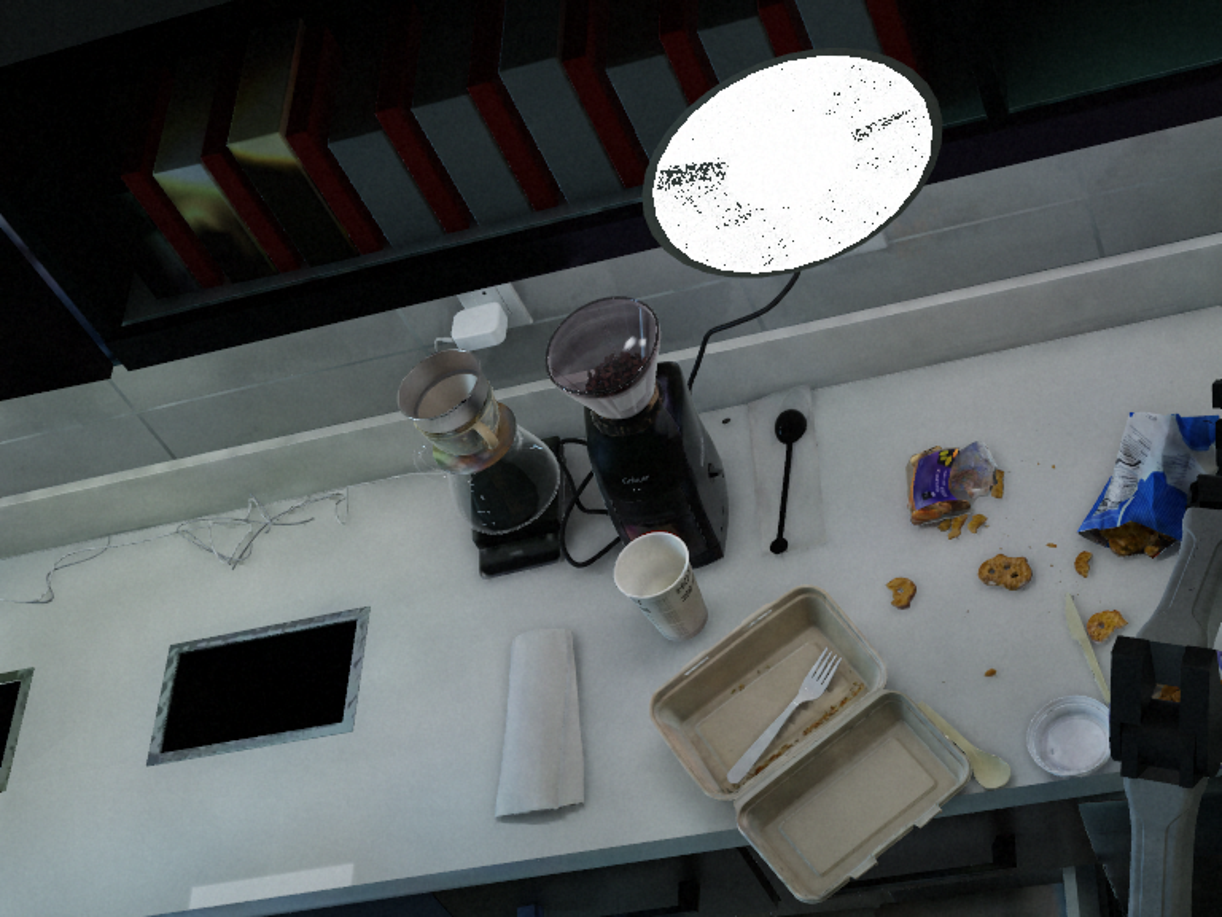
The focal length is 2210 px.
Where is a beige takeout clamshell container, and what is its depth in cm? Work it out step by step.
Location: (834, 830)
Edges: (720, 639), (893, 844)
Size in pixels = √((893 − 720)² + (844 − 639)²) = 268 px
Real size ≈ 30.4 cm
Distance from the camera = focal length × real size / size in pixels = 2210 × 30.4 / 268 = 250.7 cm
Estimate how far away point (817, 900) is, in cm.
225.7
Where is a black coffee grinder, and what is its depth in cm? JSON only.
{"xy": [621, 470], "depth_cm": 247.9}
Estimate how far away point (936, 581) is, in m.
2.474
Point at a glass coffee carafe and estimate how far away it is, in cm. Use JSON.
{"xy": [529, 479], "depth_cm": 266.9}
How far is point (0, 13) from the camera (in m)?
1.868
